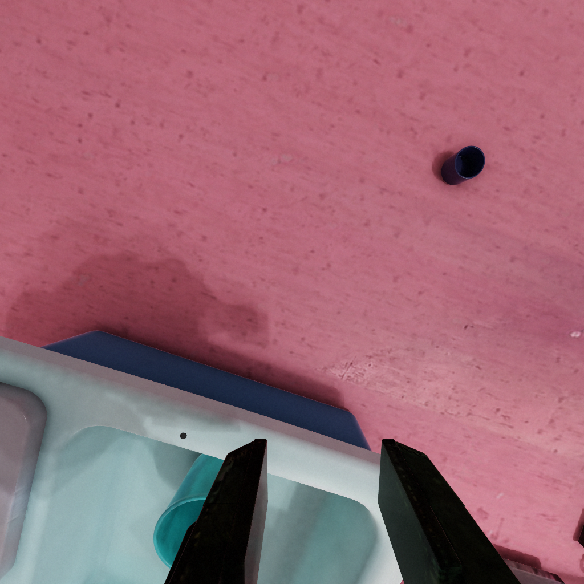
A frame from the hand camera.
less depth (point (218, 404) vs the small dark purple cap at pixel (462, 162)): point (218, 404)
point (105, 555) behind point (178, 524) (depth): 3.9 centimeters
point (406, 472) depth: 6.3 centimeters
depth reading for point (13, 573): 11.7 centimeters
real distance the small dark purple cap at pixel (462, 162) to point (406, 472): 20.7 centimeters
